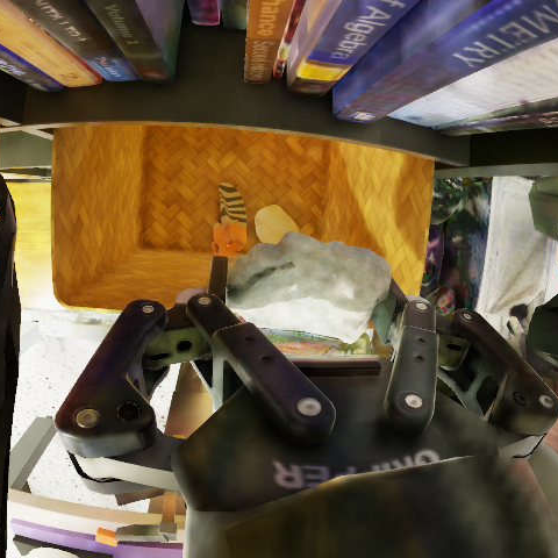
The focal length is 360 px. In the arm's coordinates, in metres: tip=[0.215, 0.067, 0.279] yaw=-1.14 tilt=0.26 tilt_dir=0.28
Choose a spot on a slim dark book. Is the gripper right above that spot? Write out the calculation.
Slim dark book: at (19, 69)
Spot straight below the gripper: (246, 222)
Offset right in the image ≈ -0.158 m
Offset up in the image ≈ 0.112 m
Image right, in the arm's axes = (cos(yaw), sin(yaw)) = (cos(-1.14), sin(-1.14)) = (0.418, -0.909)
Image up, in the arm's axes = (-sin(yaw), cos(yaw)) = (0.909, 0.418)
Move = offset right * image right + offset up * image up = -0.158 * (0.418, -0.909) + 0.112 * (0.909, 0.418) = (0.036, 0.190) m
Target = tip + move = (0.215, 0.067) + (0.036, 0.190) = (0.251, 0.257) m
Length of the move = sqrt(0.036^2 + 0.190^2) = 0.193 m
Lined up (within 0.02 m)? 0.193 >= 0.02, so no
